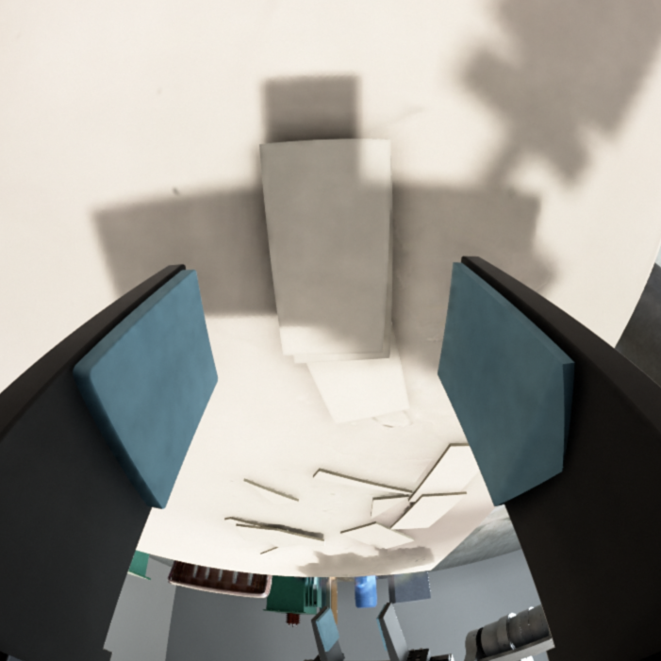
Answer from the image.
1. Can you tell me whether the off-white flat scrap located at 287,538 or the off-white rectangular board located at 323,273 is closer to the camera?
The off-white rectangular board is closer to the camera.
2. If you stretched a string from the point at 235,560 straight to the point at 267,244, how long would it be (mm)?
Close to 389 mm.
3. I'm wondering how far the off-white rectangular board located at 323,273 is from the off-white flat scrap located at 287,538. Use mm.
The distance is about 248 mm.
